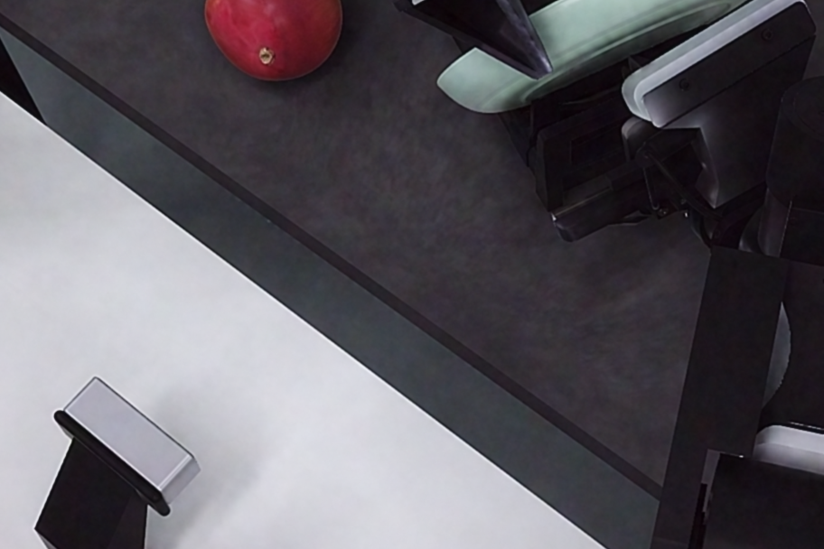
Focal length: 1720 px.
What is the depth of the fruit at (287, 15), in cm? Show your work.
Physical span ≈ 8.0 cm
Endpoints: (205, 15), (342, 15)
Span in pixels = 342 − 205 = 137 px
Distance = focal length × physical span / span in pixels = 1720 × 8.0 / 137 = 100.4 cm
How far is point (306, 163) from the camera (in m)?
1.01
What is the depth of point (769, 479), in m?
0.48
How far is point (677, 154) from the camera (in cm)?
83.0
